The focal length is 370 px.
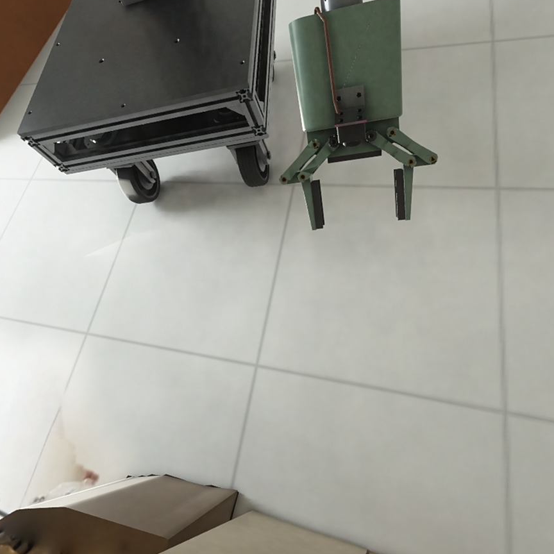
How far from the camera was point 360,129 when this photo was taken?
1.054 feet

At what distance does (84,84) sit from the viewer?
82.1cm

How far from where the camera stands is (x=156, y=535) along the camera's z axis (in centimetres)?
50.1

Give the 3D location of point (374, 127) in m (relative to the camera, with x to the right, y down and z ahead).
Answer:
(0.093, -0.143, 0.353)

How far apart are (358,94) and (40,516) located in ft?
2.304

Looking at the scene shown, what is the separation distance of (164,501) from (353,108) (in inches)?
26.26

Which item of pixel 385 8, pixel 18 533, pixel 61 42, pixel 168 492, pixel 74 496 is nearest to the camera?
pixel 385 8

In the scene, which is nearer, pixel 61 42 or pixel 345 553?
pixel 345 553

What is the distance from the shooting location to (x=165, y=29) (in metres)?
0.823

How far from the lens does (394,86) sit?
0.333m

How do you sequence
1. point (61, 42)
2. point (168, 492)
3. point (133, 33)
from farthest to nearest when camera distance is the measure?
1. point (61, 42)
2. point (133, 33)
3. point (168, 492)

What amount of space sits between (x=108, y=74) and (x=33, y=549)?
2.849 feet

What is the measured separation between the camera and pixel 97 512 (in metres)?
0.547

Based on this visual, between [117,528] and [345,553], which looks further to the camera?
[345,553]

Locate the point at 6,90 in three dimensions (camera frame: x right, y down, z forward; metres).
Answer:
(-1.139, -0.788, 1.596)

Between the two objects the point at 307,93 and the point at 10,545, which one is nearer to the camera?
the point at 307,93

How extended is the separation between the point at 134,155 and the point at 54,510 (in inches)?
27.28

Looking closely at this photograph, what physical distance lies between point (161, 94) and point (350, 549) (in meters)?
0.892

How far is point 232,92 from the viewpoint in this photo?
0.694m

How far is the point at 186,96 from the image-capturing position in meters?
0.708

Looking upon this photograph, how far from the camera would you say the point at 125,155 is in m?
0.871

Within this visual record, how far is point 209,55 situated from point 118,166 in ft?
1.322

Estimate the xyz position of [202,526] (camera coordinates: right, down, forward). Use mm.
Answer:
(-118, 398, 599)
